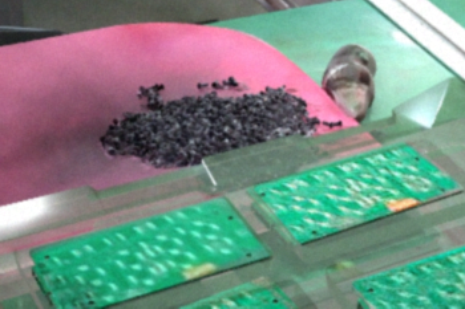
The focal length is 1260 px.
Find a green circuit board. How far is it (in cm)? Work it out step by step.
Position in the image: (122, 255)
Edge pixels: (38, 286), (249, 229)
Apparent size = √((249 − 38)² + (286 − 229)²) = 219 px
Physical size ≈ 9.5 cm
Distance = focal length × physical size / apparent size = 1260 × 9.5 / 219 = 54.7 cm
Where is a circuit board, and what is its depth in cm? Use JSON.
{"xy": [308, 210], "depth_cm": 57.4}
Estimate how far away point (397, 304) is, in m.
0.522
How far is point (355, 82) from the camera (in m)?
0.772
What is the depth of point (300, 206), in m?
0.576
